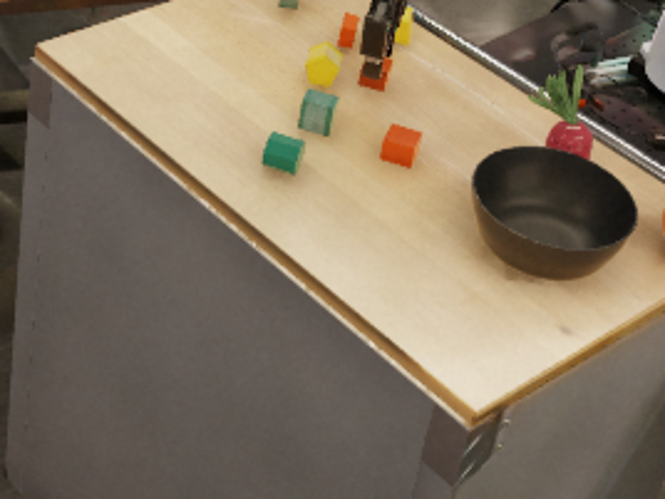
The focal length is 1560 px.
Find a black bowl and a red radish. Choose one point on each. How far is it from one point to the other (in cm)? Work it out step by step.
Black bowl: pixel (522, 224), depth ≈ 165.0 cm
Red radish: pixel (562, 132), depth ≈ 172.0 cm
Gap in the image plane ≈ 11.0 cm
Depth gap = 172.0 − 165.0 = 7.0 cm
Total distance = √(gap in the image plane² + depth gap²) = √(11.0² + 7.0²) = 13.0 cm
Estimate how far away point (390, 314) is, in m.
1.512
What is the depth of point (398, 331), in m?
1.492
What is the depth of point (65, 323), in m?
1.969
